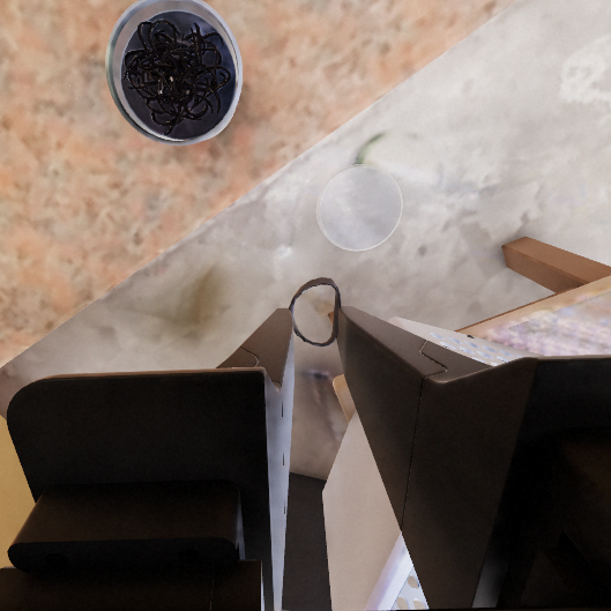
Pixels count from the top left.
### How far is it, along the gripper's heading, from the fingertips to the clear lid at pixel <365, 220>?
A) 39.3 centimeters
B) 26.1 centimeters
B) 26.1 centimeters

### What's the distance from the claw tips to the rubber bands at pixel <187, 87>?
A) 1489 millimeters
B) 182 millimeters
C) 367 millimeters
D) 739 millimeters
B) 182 millimeters

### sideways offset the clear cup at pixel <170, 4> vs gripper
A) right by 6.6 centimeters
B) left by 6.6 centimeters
B) left by 6.6 centimeters

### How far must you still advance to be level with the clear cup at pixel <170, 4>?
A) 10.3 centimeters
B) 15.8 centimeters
B) 15.8 centimeters

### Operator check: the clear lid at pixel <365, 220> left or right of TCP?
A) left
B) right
B) right

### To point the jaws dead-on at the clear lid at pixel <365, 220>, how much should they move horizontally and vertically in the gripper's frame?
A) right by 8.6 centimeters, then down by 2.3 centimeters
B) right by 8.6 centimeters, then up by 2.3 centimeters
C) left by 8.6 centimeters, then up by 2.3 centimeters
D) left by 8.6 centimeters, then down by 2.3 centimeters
A) right by 8.6 centimeters, then down by 2.3 centimeters

